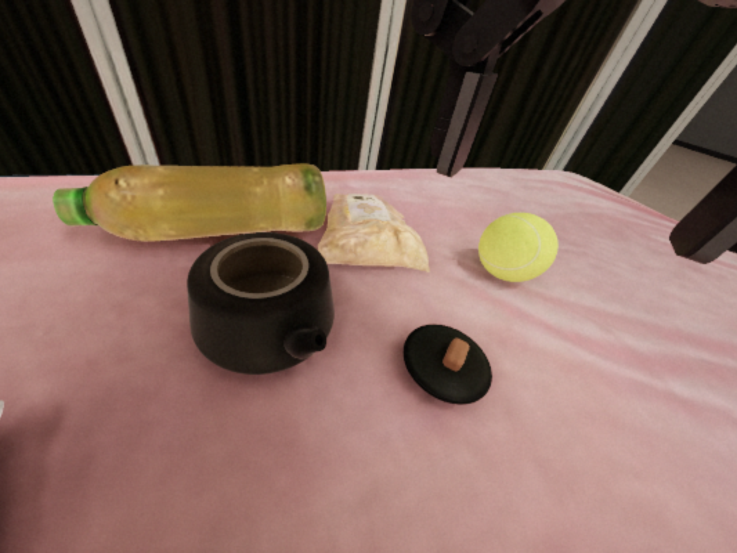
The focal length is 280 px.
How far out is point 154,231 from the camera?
0.745 ft

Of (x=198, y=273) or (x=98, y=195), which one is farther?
(x=98, y=195)

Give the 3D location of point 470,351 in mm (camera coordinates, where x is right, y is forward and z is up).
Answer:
(68, 200, -53)

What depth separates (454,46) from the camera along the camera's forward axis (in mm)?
100

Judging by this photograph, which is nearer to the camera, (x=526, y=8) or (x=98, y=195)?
(x=526, y=8)

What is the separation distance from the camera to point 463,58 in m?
0.101

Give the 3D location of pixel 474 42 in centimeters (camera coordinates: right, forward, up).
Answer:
(3.4, 9.6, 7.6)

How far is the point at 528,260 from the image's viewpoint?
25.5 centimetres

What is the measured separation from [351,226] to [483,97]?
0.606ft

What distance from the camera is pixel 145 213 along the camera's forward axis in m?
0.216

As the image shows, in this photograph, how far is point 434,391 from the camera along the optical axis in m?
0.175

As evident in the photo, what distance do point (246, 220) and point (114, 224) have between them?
0.326 feet

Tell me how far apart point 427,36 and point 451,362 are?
0.537 feet

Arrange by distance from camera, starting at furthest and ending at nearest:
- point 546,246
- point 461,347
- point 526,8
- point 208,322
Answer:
point 546,246
point 461,347
point 208,322
point 526,8

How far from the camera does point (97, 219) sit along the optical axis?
21.3cm

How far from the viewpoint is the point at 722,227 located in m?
0.092

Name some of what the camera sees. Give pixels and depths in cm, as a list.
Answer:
- small disk (441, 357): 19.1 cm
- black container (285, 310): 15.3 cm
- beige snack bag (364, 241): 26.8 cm
- yellow green drink bottle (235, 197): 23.8 cm
- yellow green tennis ball (528, 239): 25.2 cm

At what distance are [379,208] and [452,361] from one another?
189 millimetres
